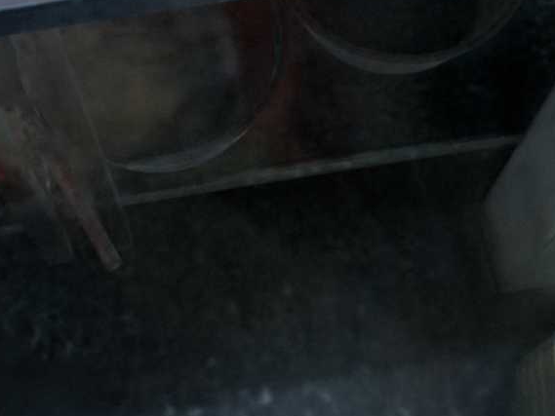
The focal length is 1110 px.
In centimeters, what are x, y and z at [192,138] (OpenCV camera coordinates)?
(-10.4, -8.5, 135.0)

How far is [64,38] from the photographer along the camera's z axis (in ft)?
4.544

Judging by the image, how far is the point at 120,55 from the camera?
138.2cm

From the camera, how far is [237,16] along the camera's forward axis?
1.397 meters

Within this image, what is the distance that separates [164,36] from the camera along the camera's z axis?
4.551 feet

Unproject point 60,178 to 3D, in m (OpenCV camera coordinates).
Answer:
(-0.252, -0.034, 1.287)

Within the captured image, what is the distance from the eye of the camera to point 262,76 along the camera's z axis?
1.388 metres

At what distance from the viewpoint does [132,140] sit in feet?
4.434

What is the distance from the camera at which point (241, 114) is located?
1.370 m

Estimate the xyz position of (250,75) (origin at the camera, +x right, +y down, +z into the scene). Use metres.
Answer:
(-0.034, -0.166, 1.378)

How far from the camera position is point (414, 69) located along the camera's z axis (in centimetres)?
147.2

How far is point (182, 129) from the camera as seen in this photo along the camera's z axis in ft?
4.440
